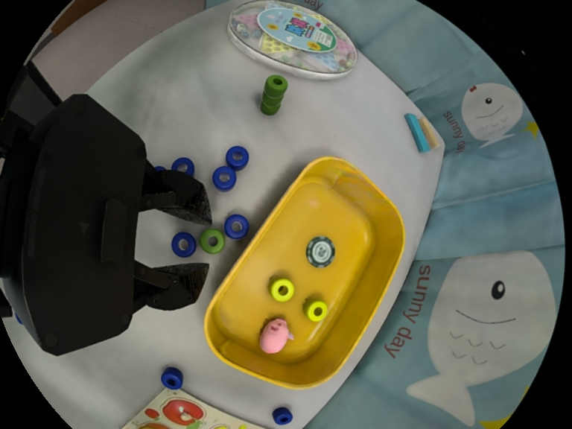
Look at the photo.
How far off is the blue bead at column 281, row 415 from whoever took this picture in centimeters? Just the number.
19.3
Tell me how far into the scene the green bead at column 204, row 241 sits, measured from the camera. (Unit: centimeters) Just the number.
20.4
Need depth of the yellow box at column 230, row 328 from the camera. (Unit: centimeters) Just the number.
21.3
Depth reading at the yellow-green bead at column 283, row 296 in centimeters? Just the number.
21.9
